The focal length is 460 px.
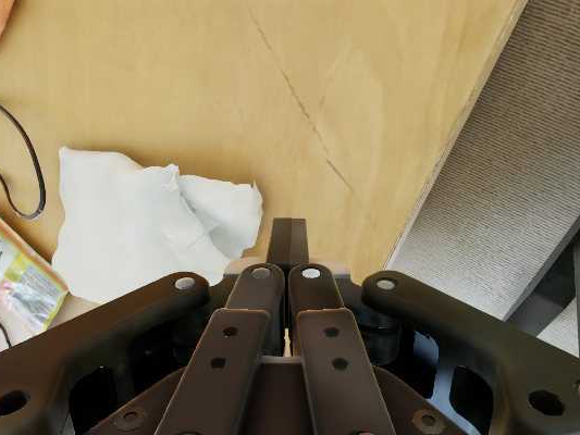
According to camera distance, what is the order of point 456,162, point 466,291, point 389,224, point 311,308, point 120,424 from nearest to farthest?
1. point 120,424
2. point 311,308
3. point 389,224
4. point 456,162
5. point 466,291

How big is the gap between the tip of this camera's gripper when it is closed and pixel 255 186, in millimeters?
112

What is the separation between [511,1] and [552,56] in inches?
30.17

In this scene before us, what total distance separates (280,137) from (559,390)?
8.02 inches

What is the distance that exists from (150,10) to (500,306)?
1.04 metres

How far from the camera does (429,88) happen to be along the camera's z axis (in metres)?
0.21

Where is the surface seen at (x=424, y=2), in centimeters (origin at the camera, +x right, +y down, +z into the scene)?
(5.9, -9.4, 19.8)

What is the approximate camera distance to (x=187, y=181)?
0.833 ft

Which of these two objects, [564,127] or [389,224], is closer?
[389,224]

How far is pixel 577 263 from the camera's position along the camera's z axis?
75.5 cm

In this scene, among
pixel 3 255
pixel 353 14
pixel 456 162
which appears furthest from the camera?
pixel 456 162

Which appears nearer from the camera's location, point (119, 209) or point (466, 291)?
point (119, 209)

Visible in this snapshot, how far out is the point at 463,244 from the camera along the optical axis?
1.05 meters

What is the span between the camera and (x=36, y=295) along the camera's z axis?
0.44 m

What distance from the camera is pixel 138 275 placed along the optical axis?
1.025ft

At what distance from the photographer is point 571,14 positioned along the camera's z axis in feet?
2.55

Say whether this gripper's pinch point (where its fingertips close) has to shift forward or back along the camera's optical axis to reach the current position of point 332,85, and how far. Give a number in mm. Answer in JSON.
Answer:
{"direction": "forward", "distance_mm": 68}

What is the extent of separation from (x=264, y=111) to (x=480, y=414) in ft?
0.65

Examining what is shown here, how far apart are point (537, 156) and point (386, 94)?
808 millimetres

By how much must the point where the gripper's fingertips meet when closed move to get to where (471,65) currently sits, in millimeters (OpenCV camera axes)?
(80, -76, 35)

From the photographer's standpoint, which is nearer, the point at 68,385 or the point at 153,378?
the point at 68,385

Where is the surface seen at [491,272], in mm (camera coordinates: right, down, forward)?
(463, 126, 1044)

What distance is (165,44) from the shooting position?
26.9cm

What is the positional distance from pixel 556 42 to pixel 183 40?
0.79 meters

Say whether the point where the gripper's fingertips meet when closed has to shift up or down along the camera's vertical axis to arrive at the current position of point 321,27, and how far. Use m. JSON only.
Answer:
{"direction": "up", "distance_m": 0.102}

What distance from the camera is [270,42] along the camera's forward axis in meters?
0.24

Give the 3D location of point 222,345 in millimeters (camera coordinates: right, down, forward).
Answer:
(-13, 24, 86)
